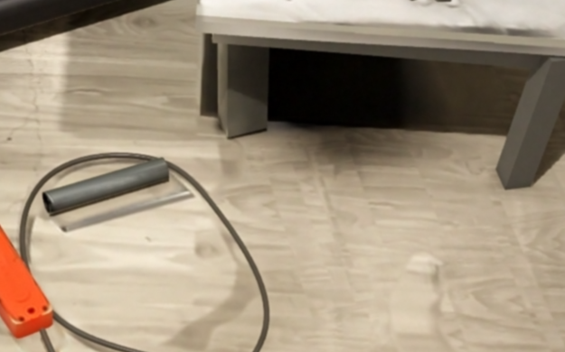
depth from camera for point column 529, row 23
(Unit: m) 1.77 metres
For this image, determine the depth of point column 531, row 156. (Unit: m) 1.93 metres
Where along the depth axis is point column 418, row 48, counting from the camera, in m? 1.80 metres
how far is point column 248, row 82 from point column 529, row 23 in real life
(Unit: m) 0.40 metres
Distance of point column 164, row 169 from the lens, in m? 1.89 metres
